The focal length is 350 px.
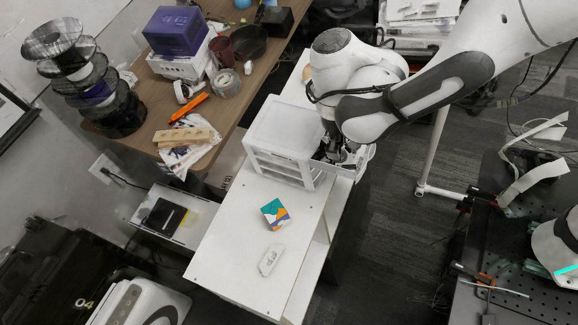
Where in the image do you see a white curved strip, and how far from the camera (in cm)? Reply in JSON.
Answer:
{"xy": [530, 174], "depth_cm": 83.2}

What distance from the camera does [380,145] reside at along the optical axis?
6.510 ft

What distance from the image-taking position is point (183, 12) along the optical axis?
1302 millimetres

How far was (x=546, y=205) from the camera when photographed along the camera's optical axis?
3.067ft

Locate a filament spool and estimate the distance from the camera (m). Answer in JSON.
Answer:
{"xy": [61, 50], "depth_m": 1.035}

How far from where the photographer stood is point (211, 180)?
1.842 m

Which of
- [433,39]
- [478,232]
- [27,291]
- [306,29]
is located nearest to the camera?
[478,232]

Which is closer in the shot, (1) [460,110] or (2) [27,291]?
(2) [27,291]

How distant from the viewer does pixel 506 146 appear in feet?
2.921

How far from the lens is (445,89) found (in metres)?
0.474

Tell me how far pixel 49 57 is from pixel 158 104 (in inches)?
17.59

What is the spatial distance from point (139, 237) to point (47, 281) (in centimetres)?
67.8

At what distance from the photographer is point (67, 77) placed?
1157 mm

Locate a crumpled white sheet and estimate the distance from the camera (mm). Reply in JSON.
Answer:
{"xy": [182, 161], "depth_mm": 1257}

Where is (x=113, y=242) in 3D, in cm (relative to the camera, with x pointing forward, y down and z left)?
(183.4, 41.6, 91.6)

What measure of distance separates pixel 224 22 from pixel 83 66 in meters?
0.725

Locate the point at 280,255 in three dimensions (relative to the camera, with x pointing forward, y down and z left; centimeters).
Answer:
(94.8, 25.0, 2.2)

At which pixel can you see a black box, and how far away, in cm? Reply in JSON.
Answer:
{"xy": [278, 17], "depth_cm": 147.3}

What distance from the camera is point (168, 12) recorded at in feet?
4.323

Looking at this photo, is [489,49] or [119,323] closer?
[489,49]

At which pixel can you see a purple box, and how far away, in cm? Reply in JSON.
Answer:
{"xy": [173, 22], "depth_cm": 128.1}

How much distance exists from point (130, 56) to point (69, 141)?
45.8cm
